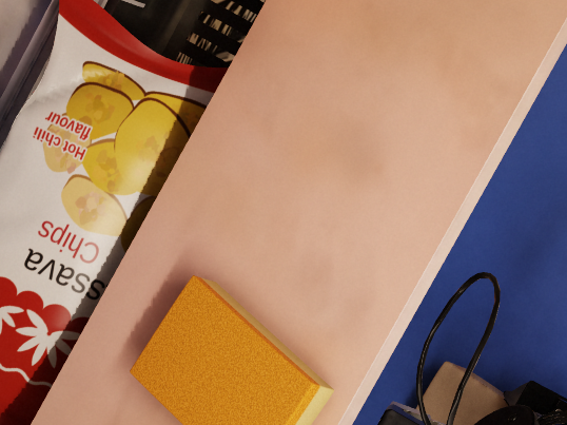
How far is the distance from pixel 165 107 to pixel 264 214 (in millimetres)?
127

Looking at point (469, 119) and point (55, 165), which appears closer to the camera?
point (469, 119)

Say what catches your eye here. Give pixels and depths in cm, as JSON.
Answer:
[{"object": "cleaning sponge", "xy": [272, 404], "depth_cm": 139.0}]

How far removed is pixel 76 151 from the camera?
1533mm

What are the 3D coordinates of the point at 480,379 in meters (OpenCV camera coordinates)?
(0.127, 0.108, 1.637)

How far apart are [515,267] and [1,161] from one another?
0.349 metres

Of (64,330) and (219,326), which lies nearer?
(219,326)

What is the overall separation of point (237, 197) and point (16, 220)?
15.4 cm

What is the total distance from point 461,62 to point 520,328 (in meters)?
0.298

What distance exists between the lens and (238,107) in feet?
4.873

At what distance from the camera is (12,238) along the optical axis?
1.538 metres

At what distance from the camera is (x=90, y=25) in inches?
61.00

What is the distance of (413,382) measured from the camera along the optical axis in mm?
1684

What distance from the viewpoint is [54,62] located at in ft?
5.056

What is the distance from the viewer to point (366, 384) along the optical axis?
1.384 m

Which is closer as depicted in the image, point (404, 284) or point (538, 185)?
point (404, 284)

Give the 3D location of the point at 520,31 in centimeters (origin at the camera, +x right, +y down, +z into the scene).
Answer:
(12.9, -9.9, 137.8)

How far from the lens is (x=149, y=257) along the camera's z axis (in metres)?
1.497
